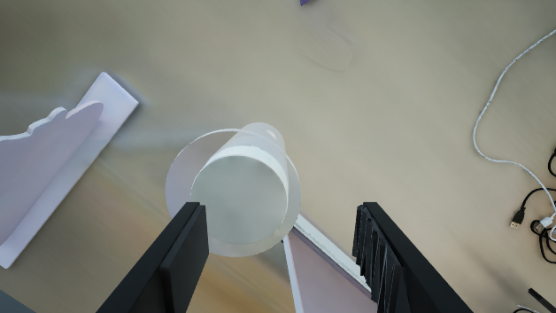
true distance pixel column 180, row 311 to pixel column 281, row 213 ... 10 centimeters.
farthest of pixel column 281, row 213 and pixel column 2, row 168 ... Pixel column 2, row 168.
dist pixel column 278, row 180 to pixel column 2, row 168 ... 40 centimeters.
